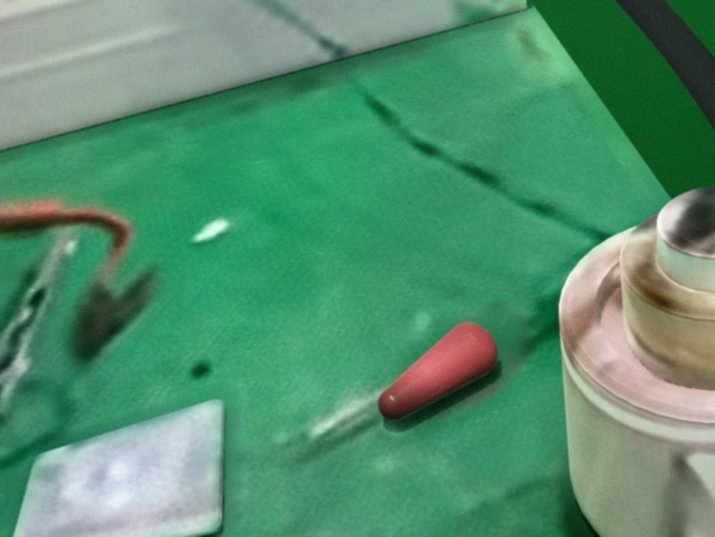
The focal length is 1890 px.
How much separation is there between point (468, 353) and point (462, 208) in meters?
0.069

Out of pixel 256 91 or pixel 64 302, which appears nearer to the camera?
pixel 64 302

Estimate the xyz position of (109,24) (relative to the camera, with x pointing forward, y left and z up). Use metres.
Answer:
(0.550, 0.072, 0.071)

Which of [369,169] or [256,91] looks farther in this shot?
[256,91]

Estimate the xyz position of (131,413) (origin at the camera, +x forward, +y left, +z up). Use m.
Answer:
(0.477, 0.057, -0.037)

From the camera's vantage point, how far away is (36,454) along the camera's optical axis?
1.545 ft

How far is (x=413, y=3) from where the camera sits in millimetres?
575

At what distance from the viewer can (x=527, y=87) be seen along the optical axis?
55.8 cm

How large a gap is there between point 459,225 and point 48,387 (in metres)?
0.119

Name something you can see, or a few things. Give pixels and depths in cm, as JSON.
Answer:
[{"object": "red tapered cylinder", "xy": [456, 360], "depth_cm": 46.2}]

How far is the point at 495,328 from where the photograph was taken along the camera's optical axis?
0.484m

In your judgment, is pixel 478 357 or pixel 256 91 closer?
pixel 478 357

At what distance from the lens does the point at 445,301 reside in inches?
19.44

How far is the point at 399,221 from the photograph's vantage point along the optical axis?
0.520 metres

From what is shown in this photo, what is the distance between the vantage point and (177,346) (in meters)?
0.494

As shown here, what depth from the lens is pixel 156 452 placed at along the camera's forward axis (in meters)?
0.462

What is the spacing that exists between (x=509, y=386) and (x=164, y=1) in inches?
6.47
